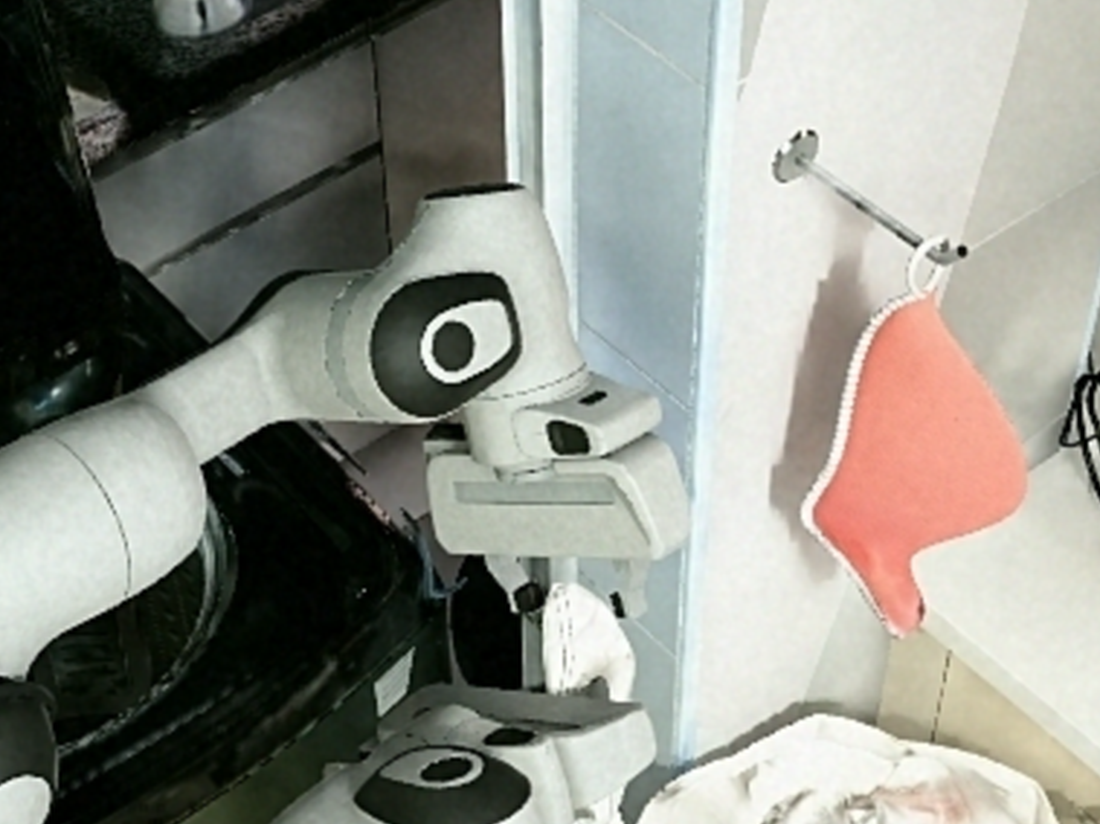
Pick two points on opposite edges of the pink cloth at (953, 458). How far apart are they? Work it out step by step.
Physical size ~ 14.3 cm
Edges: (844, 387), (1021, 502)
Apparent size = sqrt((1021 - 844)**2 + (502 - 387)**2) = 211 px
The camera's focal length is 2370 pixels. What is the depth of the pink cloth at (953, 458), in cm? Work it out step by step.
Depth = focal length * physical size / apparent size = 2370 * 14.3 / 211 = 160.6 cm
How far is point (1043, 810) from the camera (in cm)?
202.0
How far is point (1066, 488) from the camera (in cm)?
210.3
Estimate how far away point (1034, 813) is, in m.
2.031
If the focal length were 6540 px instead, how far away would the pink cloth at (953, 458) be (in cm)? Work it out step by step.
Depth = focal length * physical size / apparent size = 6540 * 14.3 / 211 = 443.2 cm
